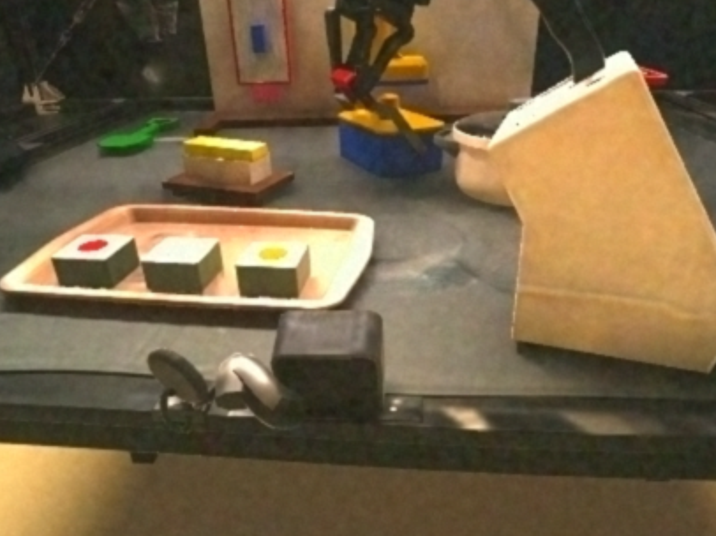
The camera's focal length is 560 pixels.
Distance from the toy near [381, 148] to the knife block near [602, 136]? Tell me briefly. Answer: Roughly 33.5 centimetres.
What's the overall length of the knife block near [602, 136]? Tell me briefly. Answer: It's 13.3 centimetres long.
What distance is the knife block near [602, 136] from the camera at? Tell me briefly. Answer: Maybe 22.8 centimetres.
